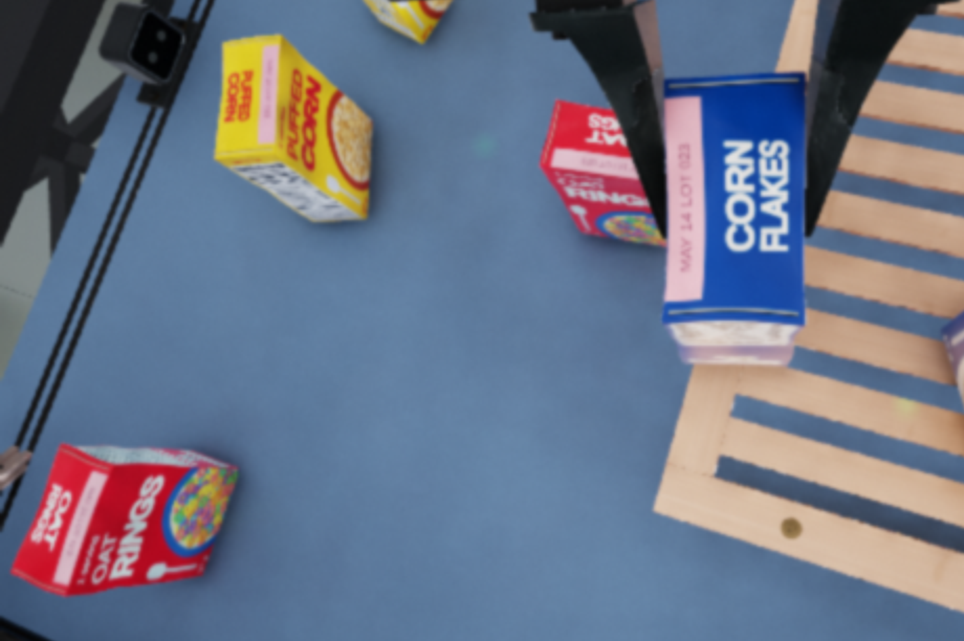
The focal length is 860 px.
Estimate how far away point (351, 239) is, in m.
0.611
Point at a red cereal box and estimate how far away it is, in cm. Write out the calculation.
Position in the image: (107, 524)
Edges: (100, 590), (151, 448)
Size in the image = sqrt((151 - 100)**2 + (590 - 448)**2) = 151 px
Real size ~ 8.8 cm
Depth = focal length * real size / size in the image = 860 * 8.8 / 151 = 50.1 cm
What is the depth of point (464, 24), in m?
0.626
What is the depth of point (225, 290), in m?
0.626
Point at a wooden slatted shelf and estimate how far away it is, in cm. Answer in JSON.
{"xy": [820, 461], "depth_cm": 35.0}
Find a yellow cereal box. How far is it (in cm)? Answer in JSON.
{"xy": [275, 149], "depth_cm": 49.2}
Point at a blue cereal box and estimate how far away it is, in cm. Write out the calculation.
Position in the image: (761, 172)
Edges: (666, 218), (804, 218)
Size in the image = 804 - 666 = 138 px
Real size ~ 3.7 cm
Depth = focal length * real size / size in the image = 860 * 3.7 / 138 = 23.1 cm
